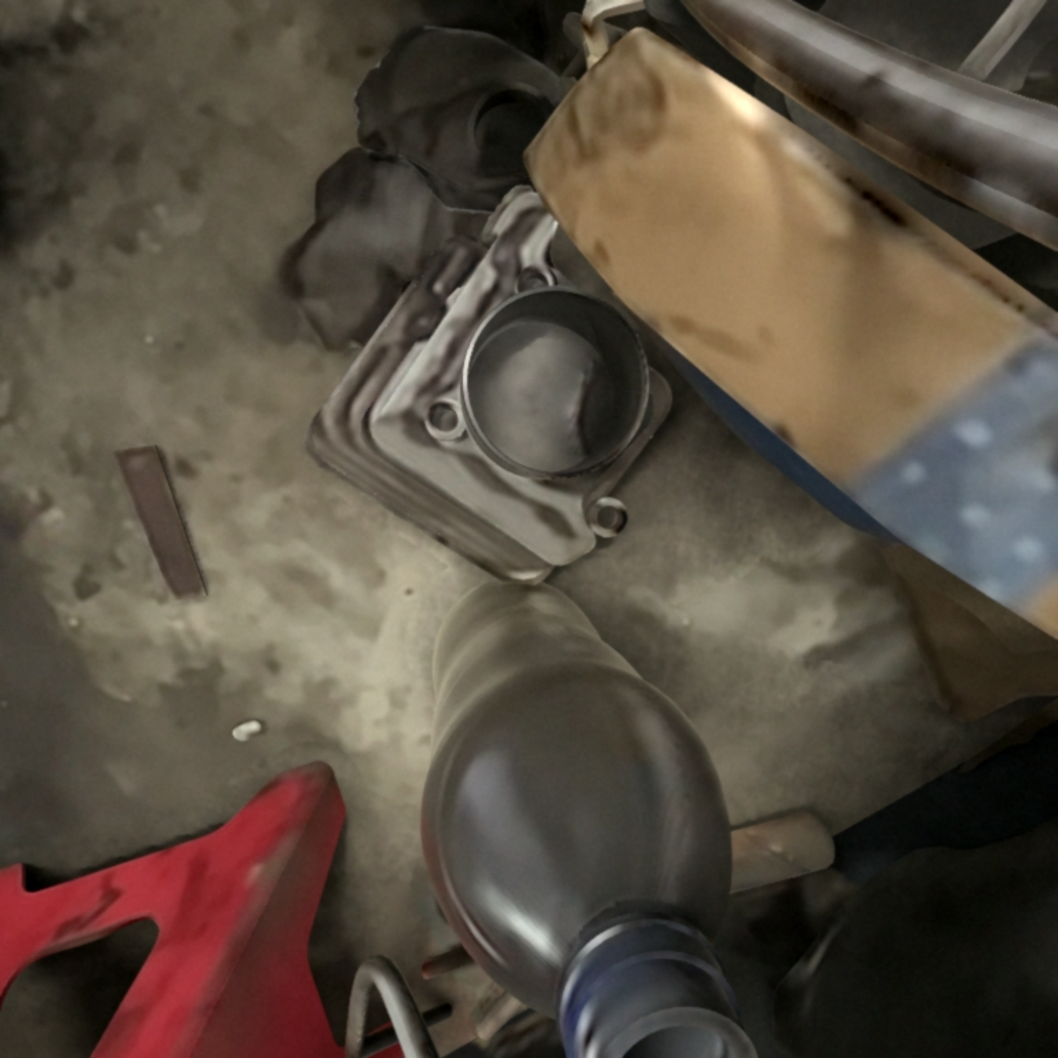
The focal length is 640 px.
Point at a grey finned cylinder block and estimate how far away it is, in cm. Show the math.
Pixel: (480, 458)
Opposite edges: (425, 533), (596, 296)
Size in pixels = sqrt((596 - 425)^2 + (533 - 296)^2) = 292 px
True size: about 13.0 cm
Depth = focal length * true size / size in pixels = 640 * 13.0 / 292 = 28.5 cm
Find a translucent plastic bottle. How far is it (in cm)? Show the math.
Pixel: (561, 740)
Opposite edges: (421, 842), (727, 806)
Size in pixels = sqrt((727 - 421)^2 + (842 - 806)^2) = 308 px
True size: about 7.6 cm
Depth = focal length * true size / size in pixels = 640 * 7.6 / 308 = 15.8 cm
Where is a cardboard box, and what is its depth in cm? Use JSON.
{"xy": [967, 489], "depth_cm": 19.4}
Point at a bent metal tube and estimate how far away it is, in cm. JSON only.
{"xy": [970, 119], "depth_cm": 11.0}
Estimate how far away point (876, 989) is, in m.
0.259
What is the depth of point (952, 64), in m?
0.181
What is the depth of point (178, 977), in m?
0.265
